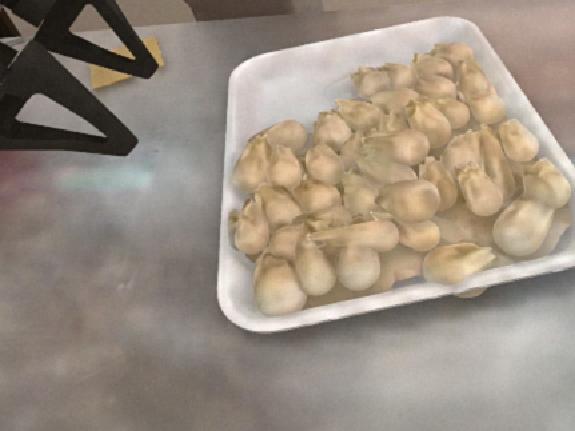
The photo places the spot at pixel (479, 222) at a depth of 33.6 cm.
Measured from the camera, the farther of the spot at pixel (275, 99) and the dumpling at (356, 274) is the spot at pixel (275, 99).
The depth of the spot at pixel (251, 218) is 36.2 cm.
The distance between the lens and the spot at pixel (472, 146) is 36.1 cm.
